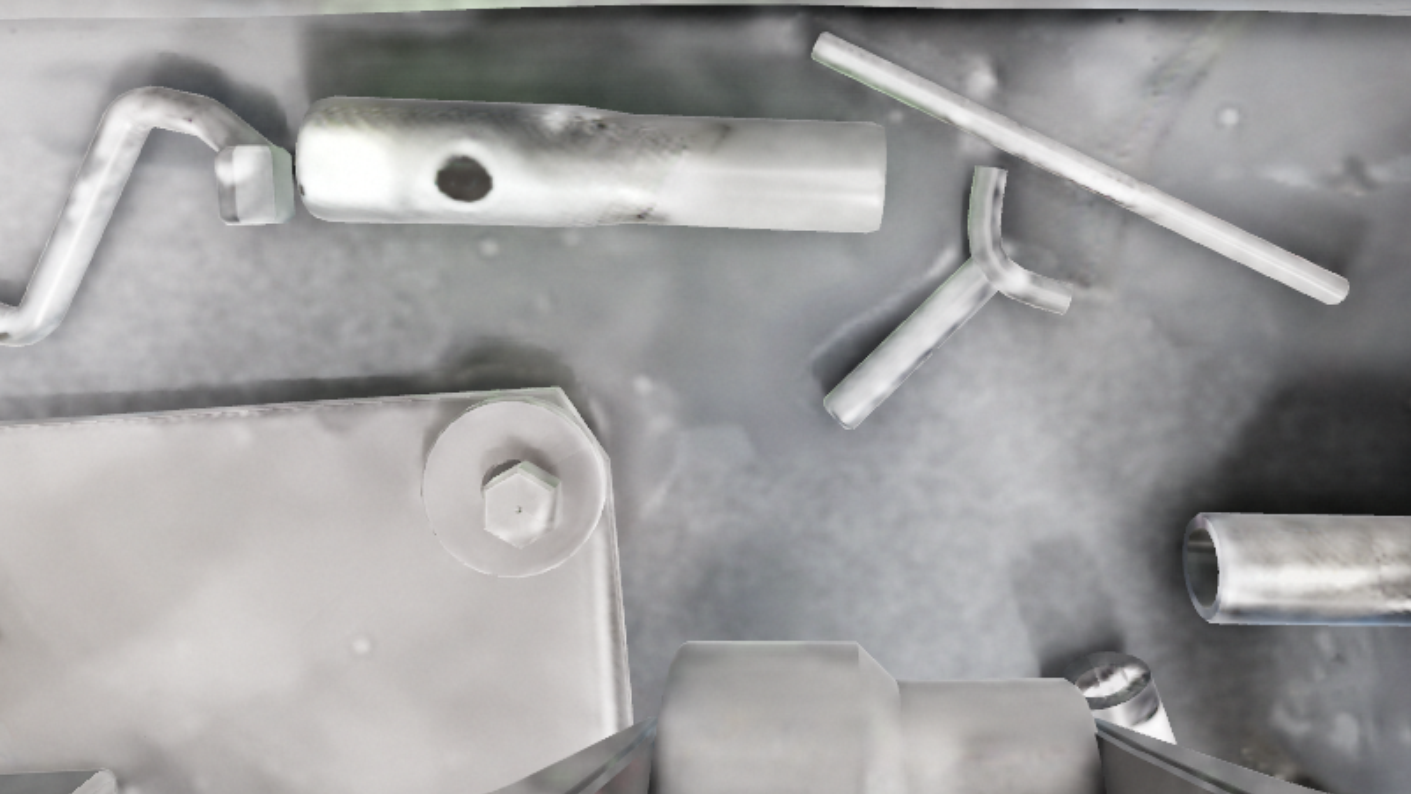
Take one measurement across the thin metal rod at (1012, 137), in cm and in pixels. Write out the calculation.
True span ≈ 10.6 cm
Opposite edges: (816, 44), (1345, 295)
Span in pixels = √((1345 - 816)² + (295 - 44)²) = 586 px
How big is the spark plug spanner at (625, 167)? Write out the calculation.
True span ≈ 9.8 cm
Opposite edges: (295, 157), (884, 176)
Span in pixels = √((884 - 295)² + (176 - 157)²) = 589 px
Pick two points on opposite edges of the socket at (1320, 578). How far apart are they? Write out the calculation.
True span ≈ 1.9 cm
Opposite edges: (1320, 624), (1322, 514)
Span in pixels = √((1322 - 1320)² + (624 - 514)²) = 110 px
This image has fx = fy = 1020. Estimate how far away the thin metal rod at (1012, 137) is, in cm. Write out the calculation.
Depth = focal length × true span / span in pixels = 1020 × 10.6 / 586 = 18.5 cm
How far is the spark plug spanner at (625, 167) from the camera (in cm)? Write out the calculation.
Depth = focal length × true span / span in pixels = 1020 × 9.8 / 589 = 17.0 cm
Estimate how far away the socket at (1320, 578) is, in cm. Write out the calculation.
Depth = focal length × true span / span in pixels = 1020 × 1.9 / 110 = 17.6 cm
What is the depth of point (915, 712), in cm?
9.9
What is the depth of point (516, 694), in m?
0.196
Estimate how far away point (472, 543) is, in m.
0.188
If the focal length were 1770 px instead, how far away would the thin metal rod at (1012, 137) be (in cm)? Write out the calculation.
Depth = focal length × true span / span in pixels = 1770 × 10.6 / 586 = 32.0 cm
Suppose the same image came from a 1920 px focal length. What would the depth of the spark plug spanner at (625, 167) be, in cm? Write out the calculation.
Depth = focal length × true span / span in pixels = 1920 × 9.8 / 589 = 31.9 cm
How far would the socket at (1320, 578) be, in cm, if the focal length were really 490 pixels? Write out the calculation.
Depth = focal length × true span / span in pixels = 490 × 1.9 / 110 = 8.5 cm
